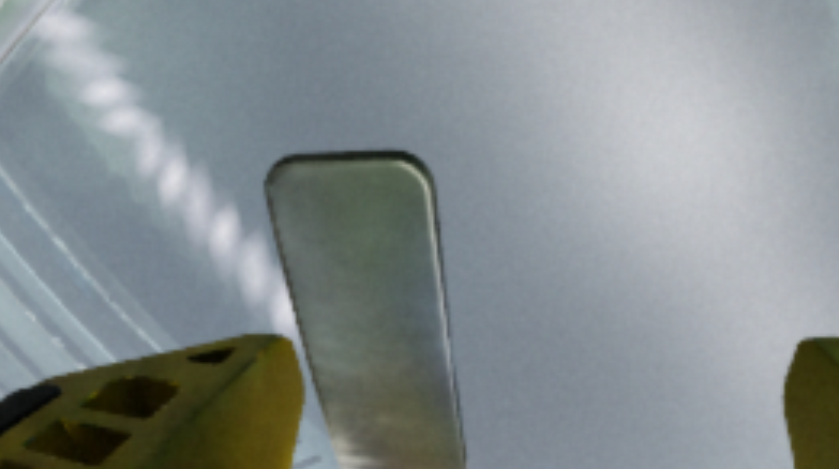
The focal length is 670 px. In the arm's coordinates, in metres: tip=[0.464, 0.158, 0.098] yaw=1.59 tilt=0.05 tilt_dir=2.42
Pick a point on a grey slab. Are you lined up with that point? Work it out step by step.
Grey slab: at (371, 239)
Spot straight below the gripper: (525, 158)
Error right in the picture: about -0.038 m
Error up in the picture: about -0.018 m
Picture right, in the arm's axes = (cos(yaw), sin(yaw)) = (cos(1.59), sin(1.59)) = (-0.019, 1.000)
Picture up, in the arm's axes = (-sin(yaw), cos(yaw)) = (-1.000, -0.019)
Move = error right * picture right + error up * picture up = -0.038 * (-0.019, 1.000) + (-0.018) * (-1.000, -0.019) = (0.019, -0.038) m
Goal = tip + move = (0.464, 0.158) + (0.019, -0.038) = (0.483, 0.120) m
Distance to move = sqrt(0.019^2 + (-0.038)^2) = 0.042 m
Lined up (within 0.02 m)? 0.042 >= 0.02, so no
